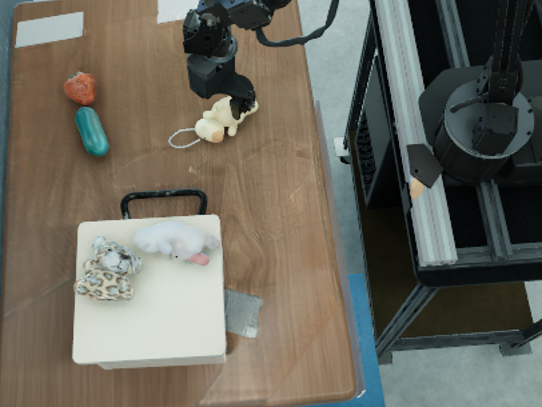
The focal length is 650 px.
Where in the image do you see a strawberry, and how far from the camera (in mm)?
(79,83), 824 mm

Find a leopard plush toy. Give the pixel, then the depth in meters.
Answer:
(107, 284), 0.624 meters

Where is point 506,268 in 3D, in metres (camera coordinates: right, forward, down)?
(0.275, 0.769, 0.077)

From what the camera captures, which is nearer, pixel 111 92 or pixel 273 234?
pixel 273 234

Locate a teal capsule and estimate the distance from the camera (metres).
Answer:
[92,143], 0.803 metres

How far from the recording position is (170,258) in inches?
26.11

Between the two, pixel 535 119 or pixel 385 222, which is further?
pixel 385 222

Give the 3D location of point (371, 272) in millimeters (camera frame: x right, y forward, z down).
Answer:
(196, 1278, 136)

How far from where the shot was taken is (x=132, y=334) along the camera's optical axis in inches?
24.88

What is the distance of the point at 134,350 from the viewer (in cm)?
62.6

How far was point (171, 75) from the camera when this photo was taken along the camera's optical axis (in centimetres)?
87.1

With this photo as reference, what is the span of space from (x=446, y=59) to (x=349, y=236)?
2.159ft

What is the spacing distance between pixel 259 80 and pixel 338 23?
927mm

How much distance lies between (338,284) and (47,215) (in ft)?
1.186

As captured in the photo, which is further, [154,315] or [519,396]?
[519,396]

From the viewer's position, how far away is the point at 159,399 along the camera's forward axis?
0.704 meters

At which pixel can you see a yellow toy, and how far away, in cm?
(206, 131), 81.1 cm

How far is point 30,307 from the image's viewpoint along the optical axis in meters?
0.745

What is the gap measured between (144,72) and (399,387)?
0.852 metres

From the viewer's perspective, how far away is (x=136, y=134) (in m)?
0.836

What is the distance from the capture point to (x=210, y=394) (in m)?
0.706
